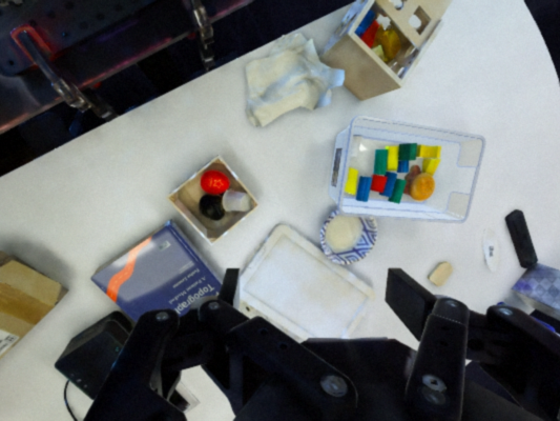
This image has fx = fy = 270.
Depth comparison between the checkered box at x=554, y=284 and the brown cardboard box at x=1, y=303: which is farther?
The checkered box
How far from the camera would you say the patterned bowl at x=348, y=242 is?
Around 70.1cm
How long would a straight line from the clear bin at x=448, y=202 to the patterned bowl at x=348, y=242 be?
Around 26.1cm
